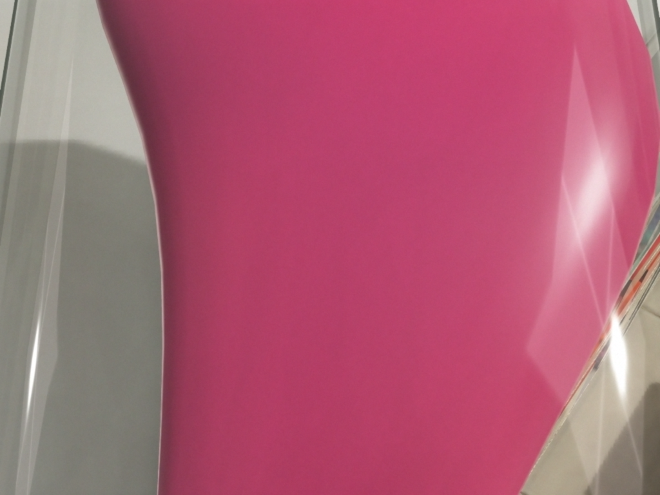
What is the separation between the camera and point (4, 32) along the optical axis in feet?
0.770

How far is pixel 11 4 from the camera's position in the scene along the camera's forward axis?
0.795 feet

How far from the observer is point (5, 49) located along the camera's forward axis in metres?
0.230

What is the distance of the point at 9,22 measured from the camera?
0.779 ft

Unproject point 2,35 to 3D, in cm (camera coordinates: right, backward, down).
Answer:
(-9.8, -23.4, -6.4)

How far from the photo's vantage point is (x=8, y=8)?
0.792 ft

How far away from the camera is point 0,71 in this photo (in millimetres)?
225

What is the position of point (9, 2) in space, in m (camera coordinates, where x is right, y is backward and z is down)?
(-0.100, -0.243, -0.076)

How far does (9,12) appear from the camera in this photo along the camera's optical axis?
0.788 ft

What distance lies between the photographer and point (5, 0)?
24.4 cm

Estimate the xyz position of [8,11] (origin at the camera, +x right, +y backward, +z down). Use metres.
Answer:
(-0.099, -0.240, -0.073)

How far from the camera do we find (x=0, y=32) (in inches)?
9.24
